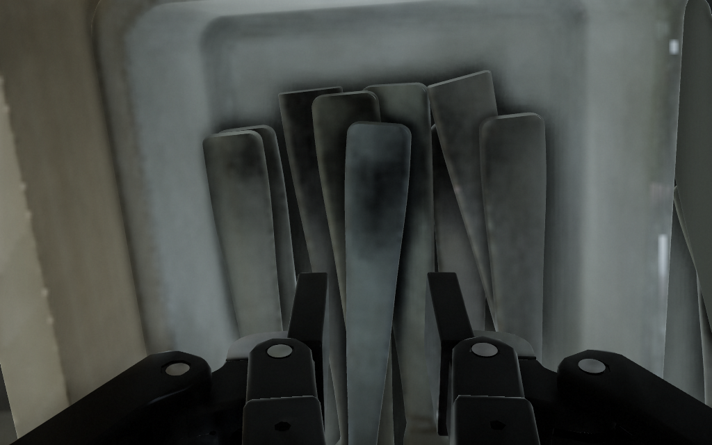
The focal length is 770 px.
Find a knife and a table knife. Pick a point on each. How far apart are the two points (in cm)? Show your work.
Knife: at (372, 320), depth: about 22.6 cm
Table knife: at (504, 185), depth: about 21.3 cm
Gap across the image: about 5.3 cm
Depth gap = 22.6 - 21.3 = 1.3 cm
Distance = sqrt(gap across the image^2 + depth gap^2) = sqrt(5.3^2 + 1.3^2) = 5.5 cm
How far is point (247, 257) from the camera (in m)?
0.22
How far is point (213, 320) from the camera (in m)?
0.22
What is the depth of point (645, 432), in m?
0.12
